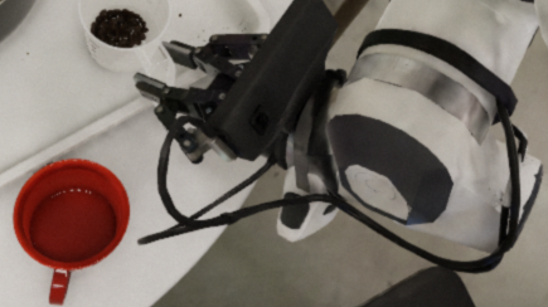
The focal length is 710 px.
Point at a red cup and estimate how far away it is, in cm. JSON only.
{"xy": [66, 222], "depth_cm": 65.2}
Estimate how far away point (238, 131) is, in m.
0.47
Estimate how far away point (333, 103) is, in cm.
53.4
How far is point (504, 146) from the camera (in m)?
0.49
